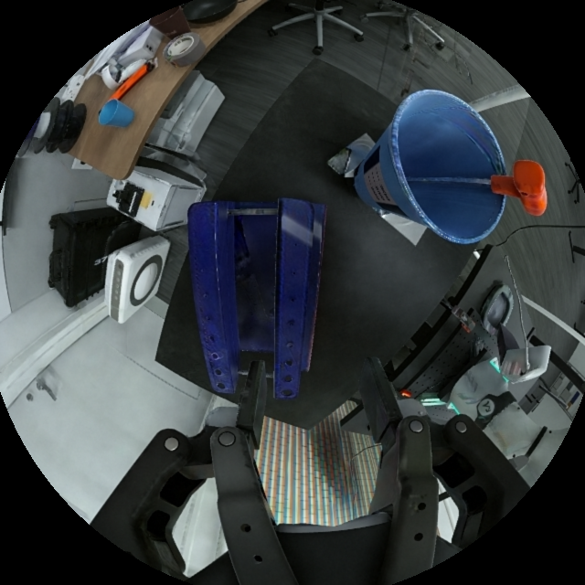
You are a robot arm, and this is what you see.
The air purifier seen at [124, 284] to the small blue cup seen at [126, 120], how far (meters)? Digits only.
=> 0.757
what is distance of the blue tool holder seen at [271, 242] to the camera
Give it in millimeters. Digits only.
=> 224
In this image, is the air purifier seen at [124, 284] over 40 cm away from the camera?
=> yes
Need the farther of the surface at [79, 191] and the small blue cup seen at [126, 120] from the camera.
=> surface at [79, 191]
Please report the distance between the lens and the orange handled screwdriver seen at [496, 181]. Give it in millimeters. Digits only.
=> 71
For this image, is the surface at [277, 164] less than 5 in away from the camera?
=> no
